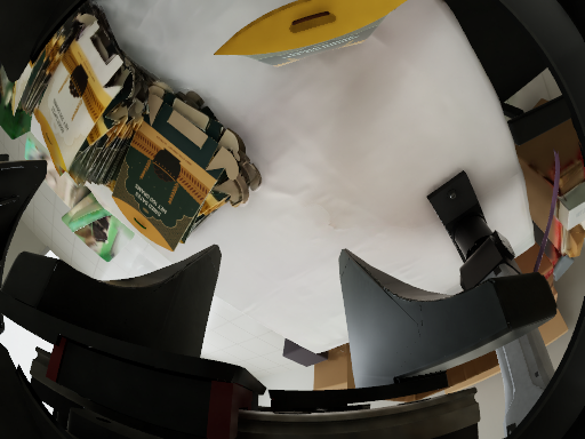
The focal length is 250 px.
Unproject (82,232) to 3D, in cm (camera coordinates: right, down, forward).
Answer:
(-126.3, 7.9, 116.8)

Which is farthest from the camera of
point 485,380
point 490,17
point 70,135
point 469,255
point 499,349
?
point 485,380

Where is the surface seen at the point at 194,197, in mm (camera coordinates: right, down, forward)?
(-135, -31, 332)

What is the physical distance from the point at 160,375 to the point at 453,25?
1.287 ft

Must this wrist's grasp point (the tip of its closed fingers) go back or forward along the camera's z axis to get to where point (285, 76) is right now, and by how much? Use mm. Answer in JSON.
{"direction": "forward", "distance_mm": 139}

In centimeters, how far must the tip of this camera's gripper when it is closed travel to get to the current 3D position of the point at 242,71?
25.1

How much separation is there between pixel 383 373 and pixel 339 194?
0.31 metres

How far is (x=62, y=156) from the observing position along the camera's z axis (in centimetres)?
26.6

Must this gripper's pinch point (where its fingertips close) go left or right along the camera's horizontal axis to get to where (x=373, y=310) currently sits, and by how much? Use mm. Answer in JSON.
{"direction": "right", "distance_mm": 39}

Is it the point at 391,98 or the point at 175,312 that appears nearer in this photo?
the point at 175,312

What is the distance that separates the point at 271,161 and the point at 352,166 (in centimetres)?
11.4

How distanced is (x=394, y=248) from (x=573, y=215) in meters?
0.86

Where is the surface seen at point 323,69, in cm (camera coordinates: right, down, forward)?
(3.8, -18.4, 27.3)

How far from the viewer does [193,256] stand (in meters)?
0.12

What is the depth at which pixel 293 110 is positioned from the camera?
1.009 feet

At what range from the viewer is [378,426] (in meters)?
0.03

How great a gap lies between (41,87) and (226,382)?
0.51 m

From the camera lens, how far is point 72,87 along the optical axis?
8.91 inches

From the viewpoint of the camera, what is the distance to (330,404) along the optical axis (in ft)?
0.20

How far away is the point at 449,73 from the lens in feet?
0.82

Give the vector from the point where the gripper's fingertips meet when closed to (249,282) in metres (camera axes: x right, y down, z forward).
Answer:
(-0.081, 0.116, 0.364)

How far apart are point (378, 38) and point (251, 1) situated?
0.16m

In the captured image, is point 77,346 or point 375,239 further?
point 375,239

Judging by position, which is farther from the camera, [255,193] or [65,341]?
[255,193]

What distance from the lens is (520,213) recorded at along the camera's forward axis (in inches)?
13.72

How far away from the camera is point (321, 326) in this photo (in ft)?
1.91

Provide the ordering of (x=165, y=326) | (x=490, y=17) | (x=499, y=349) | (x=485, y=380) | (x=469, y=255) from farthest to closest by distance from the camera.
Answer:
(x=485, y=380) > (x=490, y=17) > (x=469, y=255) > (x=499, y=349) > (x=165, y=326)
